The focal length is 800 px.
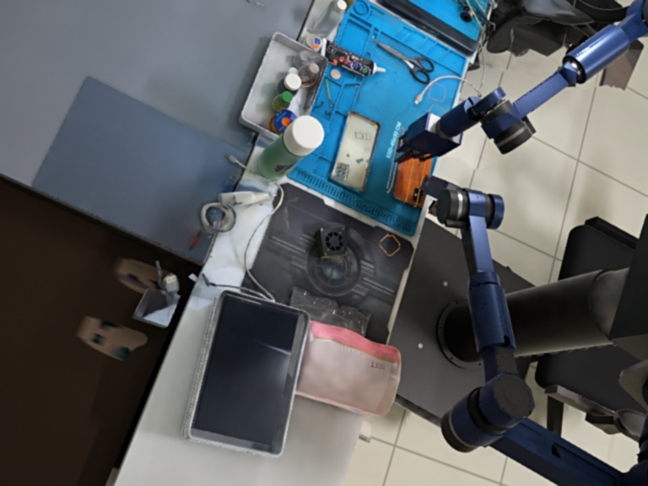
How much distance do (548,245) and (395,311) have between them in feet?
4.568

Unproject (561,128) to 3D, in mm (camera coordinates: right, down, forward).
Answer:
(895, -431, 3025)

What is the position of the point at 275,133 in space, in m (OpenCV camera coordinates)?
(-0.099, -0.223, 1.640)

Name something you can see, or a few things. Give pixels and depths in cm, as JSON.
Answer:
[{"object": "black-screened rectangular slab", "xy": [287, 401], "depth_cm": 146.7}, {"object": "phone case", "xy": [360, 151], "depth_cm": 170.8}, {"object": "cable", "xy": [227, 156], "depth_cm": 158.8}, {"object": "blue-grey mat", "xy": [157, 165], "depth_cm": 153.3}, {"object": "pink package", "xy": [353, 359], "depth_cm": 150.0}]

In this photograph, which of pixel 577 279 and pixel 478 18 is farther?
pixel 478 18

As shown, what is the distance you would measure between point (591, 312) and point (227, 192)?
2.580 feet

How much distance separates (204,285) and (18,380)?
0.367 meters

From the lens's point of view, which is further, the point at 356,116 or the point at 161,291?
the point at 356,116

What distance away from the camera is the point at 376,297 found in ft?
5.424

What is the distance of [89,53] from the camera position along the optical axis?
153.0 cm

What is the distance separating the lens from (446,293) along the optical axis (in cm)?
223.5

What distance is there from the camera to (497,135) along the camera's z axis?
139.2 cm

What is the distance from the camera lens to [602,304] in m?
1.640

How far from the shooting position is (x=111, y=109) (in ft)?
4.993

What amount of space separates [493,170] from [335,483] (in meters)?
1.615

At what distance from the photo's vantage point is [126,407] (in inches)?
57.83

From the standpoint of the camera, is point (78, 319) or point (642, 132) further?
point (642, 132)

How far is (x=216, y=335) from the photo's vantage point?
143.5cm
